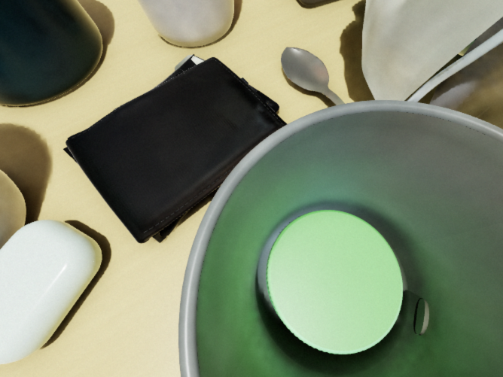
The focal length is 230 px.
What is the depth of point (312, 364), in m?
0.10
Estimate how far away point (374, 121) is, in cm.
6.1
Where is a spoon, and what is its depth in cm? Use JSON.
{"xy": [315, 80], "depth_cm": 17.0}
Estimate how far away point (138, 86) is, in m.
0.17
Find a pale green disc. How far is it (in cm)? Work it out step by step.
Pixel: (325, 254)
Edges: (283, 322), (386, 241)
Span in pixels = √((386 - 283)² + (322 - 241)²) = 131 px
Physical span ≈ 5.7 cm
Depth = focal length × physical span / span in pixels = 230 × 5.7 / 131 = 10.0 cm
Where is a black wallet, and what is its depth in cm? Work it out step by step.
Pixel: (189, 137)
Edges: (103, 198), (248, 83)
Span in pixels = √((248 - 103)² + (198 - 83)²) = 185 px
Physical span ≈ 10.9 cm
Depth = focal length × physical span / span in pixels = 230 × 10.9 / 185 = 13.6 cm
